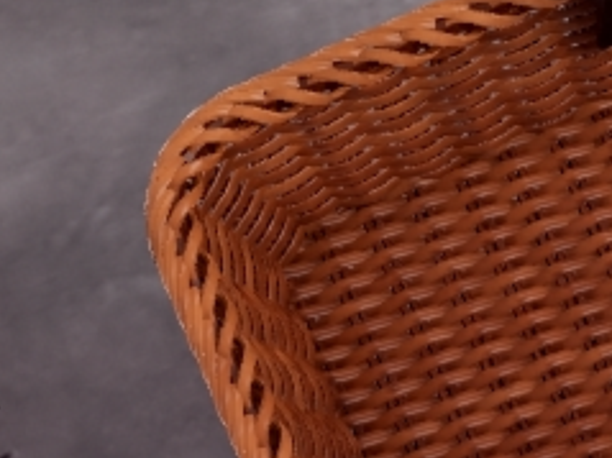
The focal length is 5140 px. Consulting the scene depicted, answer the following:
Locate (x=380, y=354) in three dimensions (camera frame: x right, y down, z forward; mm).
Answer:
(20, 34, 1395)

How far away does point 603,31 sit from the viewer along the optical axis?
1374 millimetres

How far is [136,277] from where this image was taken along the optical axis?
1529 millimetres

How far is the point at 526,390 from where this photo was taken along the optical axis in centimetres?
138.7

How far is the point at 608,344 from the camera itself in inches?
54.64

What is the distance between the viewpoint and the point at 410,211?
1406 millimetres

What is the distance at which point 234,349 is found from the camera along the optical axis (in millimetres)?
1346

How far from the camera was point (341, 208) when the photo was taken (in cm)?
141.0

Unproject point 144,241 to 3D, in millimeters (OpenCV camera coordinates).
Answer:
(-48, 4, 1533)

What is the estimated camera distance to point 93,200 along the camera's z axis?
5.050 ft

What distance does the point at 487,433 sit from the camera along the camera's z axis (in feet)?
4.544
